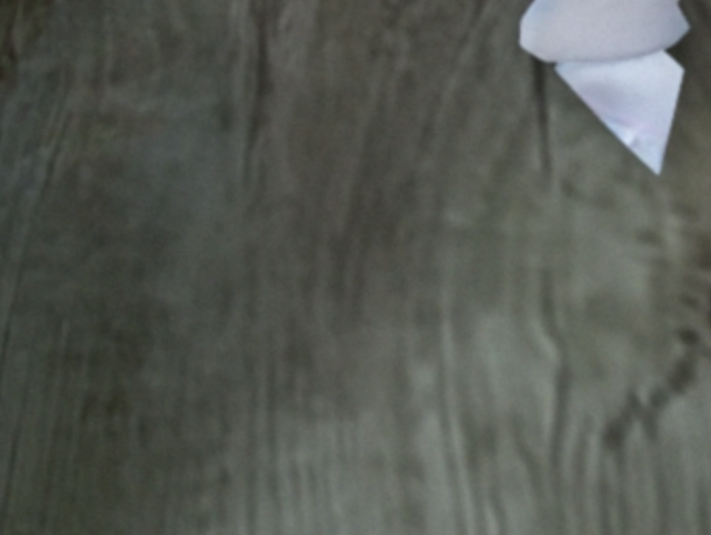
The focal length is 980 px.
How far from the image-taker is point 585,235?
23.0cm

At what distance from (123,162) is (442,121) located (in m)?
0.088

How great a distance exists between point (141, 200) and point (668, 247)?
13.6 centimetres

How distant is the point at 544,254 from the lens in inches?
9.07

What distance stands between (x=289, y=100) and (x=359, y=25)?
29mm

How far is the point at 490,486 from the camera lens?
0.213 metres

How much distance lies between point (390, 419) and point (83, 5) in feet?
0.523

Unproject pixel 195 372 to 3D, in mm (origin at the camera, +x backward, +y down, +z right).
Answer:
(-241, 25, -38)

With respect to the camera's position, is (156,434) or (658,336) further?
(156,434)

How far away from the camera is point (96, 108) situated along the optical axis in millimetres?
279

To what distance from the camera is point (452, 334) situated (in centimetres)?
22.8

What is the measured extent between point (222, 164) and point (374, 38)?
2.11 inches

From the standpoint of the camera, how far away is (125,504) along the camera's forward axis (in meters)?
0.233

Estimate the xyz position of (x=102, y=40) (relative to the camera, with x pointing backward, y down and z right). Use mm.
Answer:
(-288, -66, -73)

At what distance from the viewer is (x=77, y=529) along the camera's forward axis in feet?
0.765

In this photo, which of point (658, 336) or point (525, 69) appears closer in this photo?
point (658, 336)

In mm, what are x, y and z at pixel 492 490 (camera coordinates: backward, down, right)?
(-213, 49, 30)

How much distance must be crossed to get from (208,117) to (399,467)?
0.111 meters

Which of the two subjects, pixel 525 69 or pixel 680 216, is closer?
pixel 680 216

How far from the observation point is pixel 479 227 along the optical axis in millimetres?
237

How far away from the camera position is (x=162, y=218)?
26.0 cm
